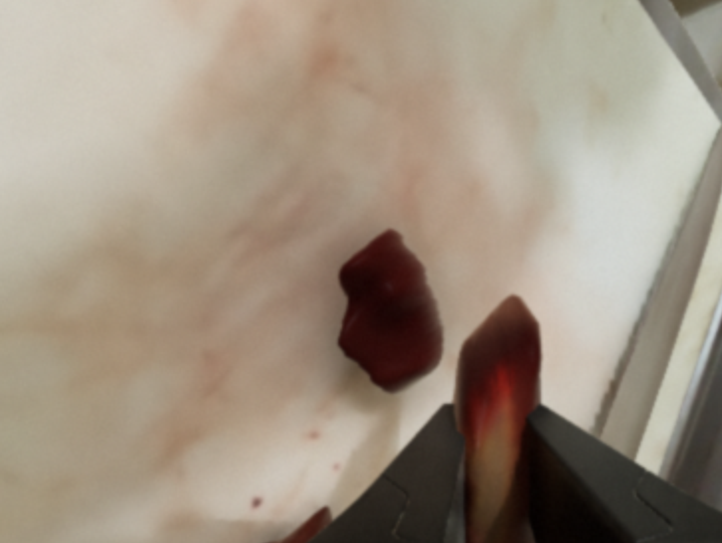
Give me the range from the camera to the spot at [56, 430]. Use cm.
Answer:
15.4cm.
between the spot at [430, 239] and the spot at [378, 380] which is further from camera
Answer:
The spot at [430, 239].
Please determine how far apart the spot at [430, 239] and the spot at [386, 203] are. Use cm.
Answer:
2.5cm.
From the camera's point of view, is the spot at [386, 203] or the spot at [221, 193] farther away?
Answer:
The spot at [386, 203].
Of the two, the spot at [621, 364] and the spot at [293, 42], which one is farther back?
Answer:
The spot at [621, 364].
